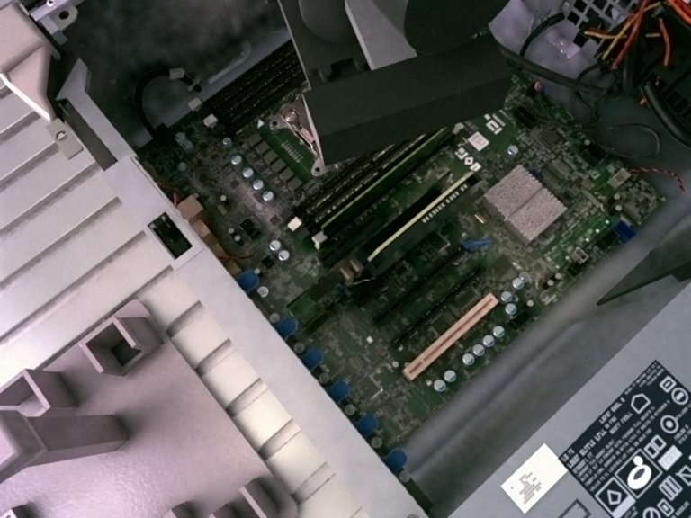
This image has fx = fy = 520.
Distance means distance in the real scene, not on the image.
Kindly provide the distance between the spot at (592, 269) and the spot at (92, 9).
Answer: About 390 mm apart.
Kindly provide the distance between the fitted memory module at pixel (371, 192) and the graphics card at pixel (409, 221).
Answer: About 62 mm apart.
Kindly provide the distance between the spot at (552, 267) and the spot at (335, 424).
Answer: About 243 mm apart.
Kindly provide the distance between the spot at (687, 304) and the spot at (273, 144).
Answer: About 312 mm apart.
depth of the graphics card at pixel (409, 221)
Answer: 336 mm, roughly.
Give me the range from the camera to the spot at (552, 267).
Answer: Close to 396 mm.
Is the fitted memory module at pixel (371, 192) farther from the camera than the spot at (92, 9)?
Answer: yes
